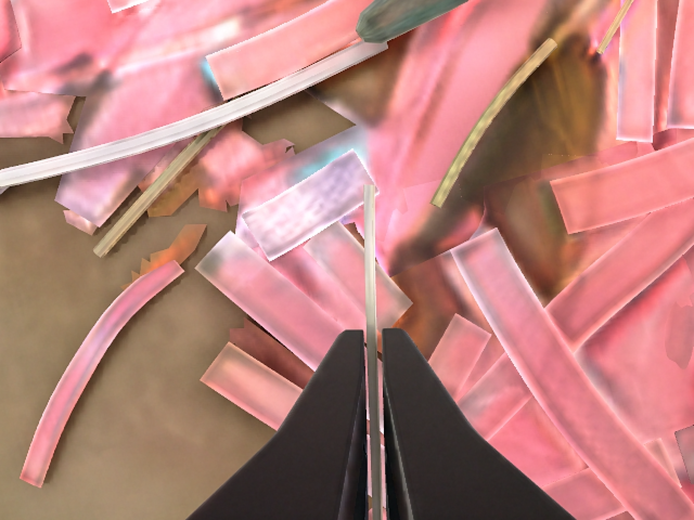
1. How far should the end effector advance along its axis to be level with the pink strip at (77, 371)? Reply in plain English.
In the pointing direction, the distance still to close between the jaws and the pink strip at (77, 371) is 6.7 centimeters.
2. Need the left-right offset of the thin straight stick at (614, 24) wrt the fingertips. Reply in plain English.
I need to move sideways to line up with the thin straight stick at (614, 24), and the move is 6.0 centimeters right.
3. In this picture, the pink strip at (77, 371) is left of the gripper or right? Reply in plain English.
To center on the pink strip at (77, 371), the arm must translate left.
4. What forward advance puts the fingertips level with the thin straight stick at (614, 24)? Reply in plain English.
The fingertips would draw level with the thin straight stick at (614, 24) after a forward move of 11.2 centimeters.
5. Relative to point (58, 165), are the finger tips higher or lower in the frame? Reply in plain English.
The finger tips are lower in the frame.
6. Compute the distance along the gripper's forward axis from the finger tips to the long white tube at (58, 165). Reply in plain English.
The approach depth from the fingertips to the long white tube at (58, 165) is about 9.1 centimeters.
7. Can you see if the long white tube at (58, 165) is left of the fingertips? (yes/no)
yes
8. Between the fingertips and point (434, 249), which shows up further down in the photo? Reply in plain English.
In the photo, the fingertips appear further down.
